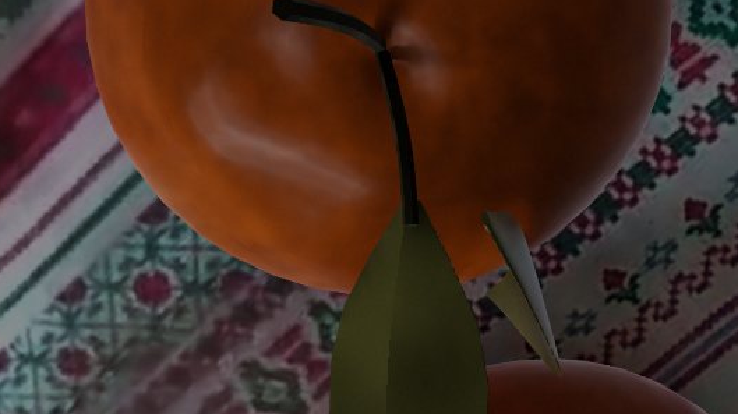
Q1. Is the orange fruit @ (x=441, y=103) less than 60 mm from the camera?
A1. nope

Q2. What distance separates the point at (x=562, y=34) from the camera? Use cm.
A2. approx. 13.2 cm

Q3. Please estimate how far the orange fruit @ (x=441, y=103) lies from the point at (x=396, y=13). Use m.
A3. approx. 0.011 m

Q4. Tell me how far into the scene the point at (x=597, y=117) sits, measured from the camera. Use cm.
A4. approx. 14.0 cm

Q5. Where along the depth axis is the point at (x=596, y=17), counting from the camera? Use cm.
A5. approx. 13.5 cm

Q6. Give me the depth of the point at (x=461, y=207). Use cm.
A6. approx. 13.7 cm

